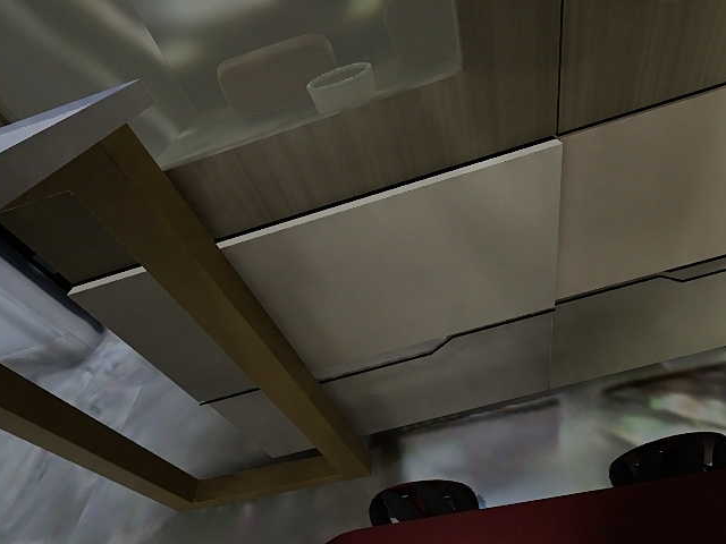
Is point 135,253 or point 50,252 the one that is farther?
point 50,252

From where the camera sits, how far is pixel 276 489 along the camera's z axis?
75.1 centimetres

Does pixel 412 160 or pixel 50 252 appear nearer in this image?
pixel 412 160

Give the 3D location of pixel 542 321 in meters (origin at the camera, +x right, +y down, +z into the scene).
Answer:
(0.290, 0.079, 0.557)

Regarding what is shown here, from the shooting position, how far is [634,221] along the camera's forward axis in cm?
44.6

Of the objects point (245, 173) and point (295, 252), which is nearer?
point (245, 173)

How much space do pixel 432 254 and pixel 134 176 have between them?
31.4 cm

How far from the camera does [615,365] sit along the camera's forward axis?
655 mm

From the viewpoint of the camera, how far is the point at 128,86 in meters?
0.294

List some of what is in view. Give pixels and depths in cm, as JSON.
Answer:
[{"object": "drawer", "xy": [396, 294], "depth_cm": 48.5}]

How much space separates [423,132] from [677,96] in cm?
27.7

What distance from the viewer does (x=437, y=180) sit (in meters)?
0.385

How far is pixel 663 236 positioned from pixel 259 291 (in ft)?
1.797

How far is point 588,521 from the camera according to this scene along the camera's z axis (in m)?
0.317

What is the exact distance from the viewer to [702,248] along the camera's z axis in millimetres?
483

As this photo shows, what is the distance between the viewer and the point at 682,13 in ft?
1.008

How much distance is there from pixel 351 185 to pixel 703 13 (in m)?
0.366

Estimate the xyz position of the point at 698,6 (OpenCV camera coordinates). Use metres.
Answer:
(0.304, -0.241, 0.304)
